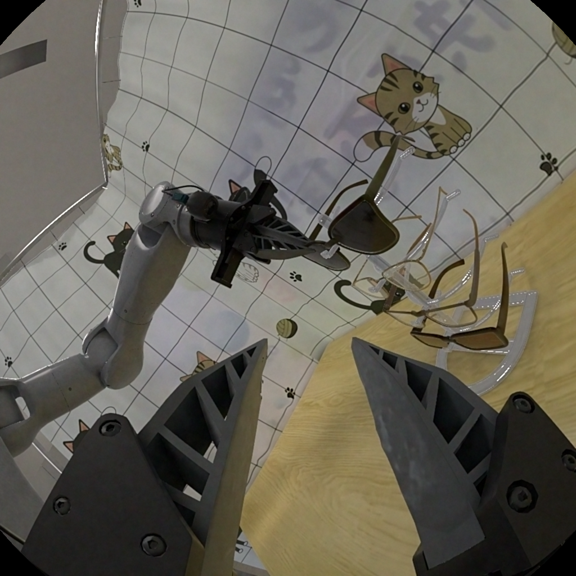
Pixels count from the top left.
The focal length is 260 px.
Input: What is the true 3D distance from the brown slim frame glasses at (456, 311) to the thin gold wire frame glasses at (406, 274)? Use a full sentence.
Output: The vector from the brown slim frame glasses at (456, 311) to the thin gold wire frame glasses at (406, 274) has a length of 6.0 cm.
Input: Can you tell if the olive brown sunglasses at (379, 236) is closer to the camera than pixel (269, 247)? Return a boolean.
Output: true
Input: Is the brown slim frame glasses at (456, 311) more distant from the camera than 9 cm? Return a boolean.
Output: true
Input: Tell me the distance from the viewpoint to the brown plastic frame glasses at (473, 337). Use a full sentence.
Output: Measured from the camera, the brown plastic frame glasses at (473, 337) is 21.1 cm away.
